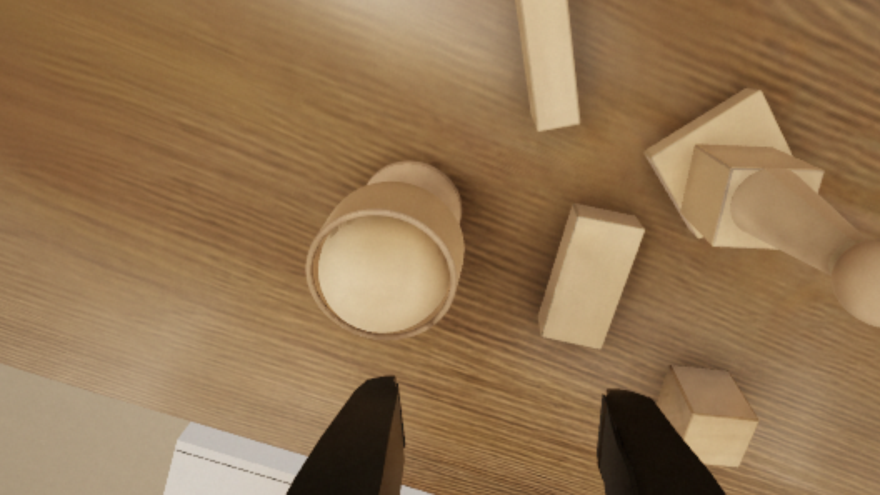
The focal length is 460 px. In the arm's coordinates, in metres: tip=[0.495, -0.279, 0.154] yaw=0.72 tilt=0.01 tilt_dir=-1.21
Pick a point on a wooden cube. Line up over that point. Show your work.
Wooden cube: pixel (719, 179)
Going straight down, the gripper lands at: (498, 250)
Error right in the image ~ 0.075 m
Error up in the image ~ 0.045 m
Image right, in the arm's axes = (cos(yaw), sin(yaw)) = (cos(0.72), sin(0.72)) = (0.752, 0.659)
Image up, in the arm's axes = (-sin(yaw), cos(yaw)) = (-0.659, 0.752)
Move = error right * image right + error up * image up = 0.075 * (0.752, 0.659) + 0.045 * (-0.659, 0.752) = (0.027, 0.083) m
Target = tip + move = (0.495, -0.279) + (0.027, 0.083) = (0.522, -0.196) m
Distance to move = sqrt(0.027**2 + 0.083**2) = 0.087 m
Lined up to begin with (within 0.02 m)? 0.087 >= 0.02, so no
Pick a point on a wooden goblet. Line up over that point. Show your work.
Wooden goblet: pixel (400, 199)
Going straight down, the gripper lands at: (498, 250)
Error right in the image ~ -0.031 m
Error up in the image ~ 0.044 m
Image right, in the arm's axes = (cos(yaw), sin(yaw)) = (cos(0.72), sin(0.72)) = (0.752, 0.659)
Image up, in the arm's axes = (-sin(yaw), cos(yaw)) = (-0.659, 0.752)
Move = error right * image right + error up * image up = -0.031 * (0.752, 0.659) + 0.044 * (-0.659, 0.752) = (-0.052, 0.013) m
Target = tip + move = (0.495, -0.279) + (-0.052, 0.013) = (0.443, -0.266) m
Distance to move = sqrt((-0.052)**2 + 0.013**2) = 0.054 m
Lined up to begin with (within 0.02 m)? 0.054 >= 0.02, so no
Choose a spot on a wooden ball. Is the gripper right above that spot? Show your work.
Wooden ball: pixel (382, 275)
Going straight down, the gripper lands at: (498, 250)
Error right in the image ~ -0.032 m
Error up in the image ~ 0.028 m (measured in the arm's xy plane; from this camera angle, the point appears below the landing spot)
Image right, in the arm's axes = (cos(yaw), sin(yaw)) = (cos(0.72), sin(0.72)) = (0.752, 0.659)
Image up, in the arm's axes = (-sin(yaw), cos(yaw)) = (-0.659, 0.752)
Move = error right * image right + error up * image up = -0.032 * (0.752, 0.659) + 0.028 * (-0.659, 0.752) = (-0.043, 0.000) m
Target = tip + move = (0.495, -0.279) + (-0.043, 0.000) = (0.452, -0.279) m
Distance to move = sqrt((-0.043)**2 + 0.000**2) = 0.043 m
Lined up (within 0.02 m)? 0.043 >= 0.02, so no
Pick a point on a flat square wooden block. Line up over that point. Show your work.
Flat square wooden block: pixel (672, 165)
Going straight down, the gripper lands at: (498, 250)
Error right in the image ~ 0.068 m
Error up in the image ~ 0.041 m
Image right, in the arm's axes = (cos(yaw), sin(yaw)) = (cos(0.72), sin(0.72)) = (0.752, 0.659)
Image up, in the arm's axes = (-sin(yaw), cos(yaw)) = (-0.659, 0.752)
Move = error right * image right + error up * image up = 0.068 * (0.752, 0.659) + 0.041 * (-0.659, 0.752) = (0.024, 0.076) m
Target = tip + move = (0.495, -0.279) + (0.024, 0.076) = (0.519, -0.203) m
Distance to move = sqrt(0.024**2 + 0.076**2) = 0.080 m
Lined up to begin with (within 0.02 m)? 0.080 >= 0.02, so no
